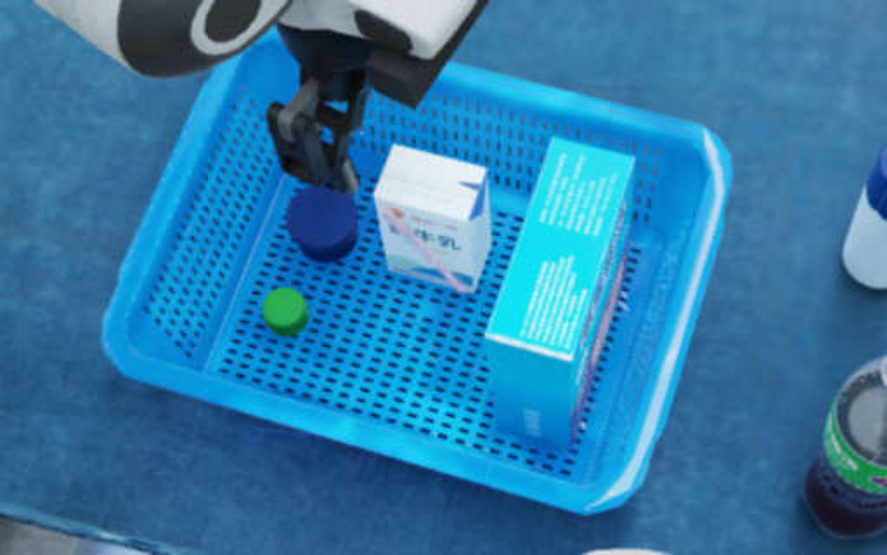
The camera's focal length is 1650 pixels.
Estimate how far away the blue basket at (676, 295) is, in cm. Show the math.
Real span ≈ 35.2 cm
Edge pixels: (161, 175), (691, 334)
Span in the image = √((691 - 161)² + (334 - 175)²) = 553 px
Distance = focal length · real span / span in the image = 1650 · 35.2 / 553 = 105.0 cm
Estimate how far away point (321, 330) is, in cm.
111.7
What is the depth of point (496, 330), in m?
0.934
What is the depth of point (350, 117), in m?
0.918
